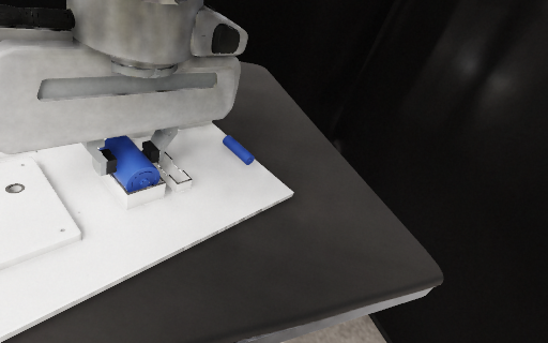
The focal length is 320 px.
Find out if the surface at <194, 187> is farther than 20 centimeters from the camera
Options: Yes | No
Yes
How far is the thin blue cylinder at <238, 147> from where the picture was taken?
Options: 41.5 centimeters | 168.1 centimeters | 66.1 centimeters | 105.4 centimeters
41.5 centimeters
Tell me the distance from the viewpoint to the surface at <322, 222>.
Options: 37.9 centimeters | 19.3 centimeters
37.9 centimeters
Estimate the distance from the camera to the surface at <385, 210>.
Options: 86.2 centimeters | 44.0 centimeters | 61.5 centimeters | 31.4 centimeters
44.0 centimeters
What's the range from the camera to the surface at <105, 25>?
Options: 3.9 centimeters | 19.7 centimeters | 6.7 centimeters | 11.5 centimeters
19.7 centimeters
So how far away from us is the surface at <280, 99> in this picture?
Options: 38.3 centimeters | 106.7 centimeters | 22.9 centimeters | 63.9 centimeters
63.9 centimeters
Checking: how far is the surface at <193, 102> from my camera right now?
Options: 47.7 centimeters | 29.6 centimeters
29.6 centimeters
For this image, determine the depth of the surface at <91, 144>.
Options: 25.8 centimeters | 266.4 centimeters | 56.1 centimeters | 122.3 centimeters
25.8 centimeters
